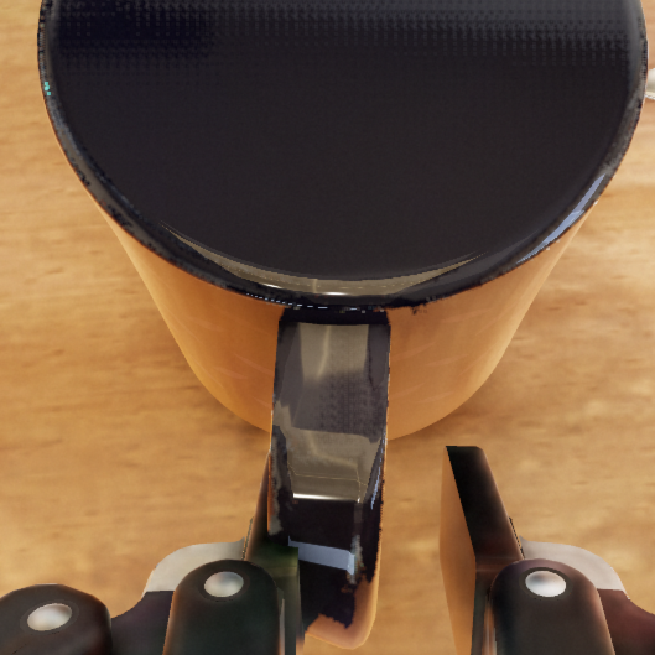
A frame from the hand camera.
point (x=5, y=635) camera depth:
89 mm
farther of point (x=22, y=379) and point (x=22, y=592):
point (x=22, y=379)
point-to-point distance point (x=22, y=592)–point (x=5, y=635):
7 mm
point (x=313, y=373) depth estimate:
109 mm
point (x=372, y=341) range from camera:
109 mm
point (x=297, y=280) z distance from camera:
103 mm
